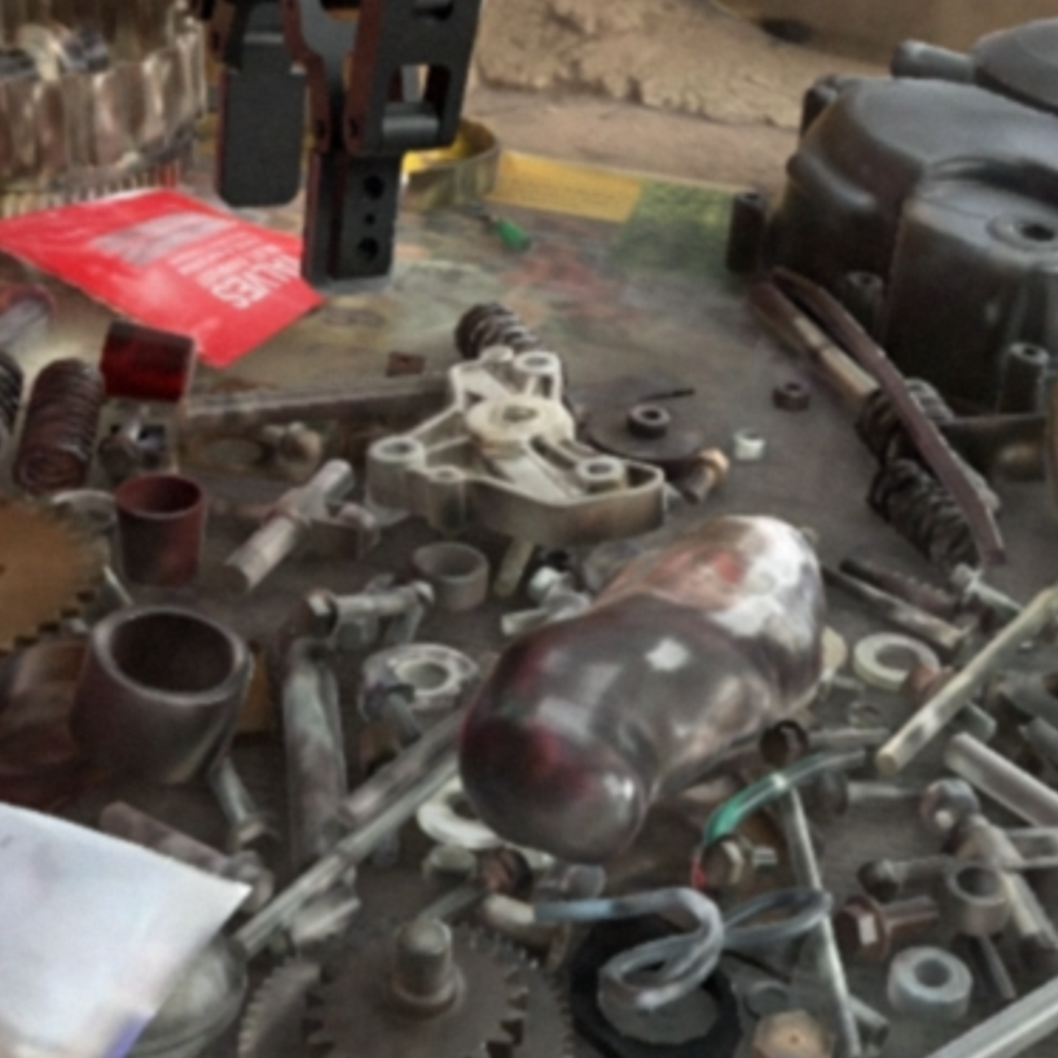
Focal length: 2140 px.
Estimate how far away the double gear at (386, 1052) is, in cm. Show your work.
Actual span ≈ 6.2 cm
Edge pixels: (238, 1052), (572, 1052)
Apparent span = 572 − 238 = 334 px
Distance = focal length × actual span / apparent span = 2140 × 6.2 / 334 = 39.7 cm
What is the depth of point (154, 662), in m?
0.49
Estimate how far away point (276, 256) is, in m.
0.72
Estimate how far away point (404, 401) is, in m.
0.63
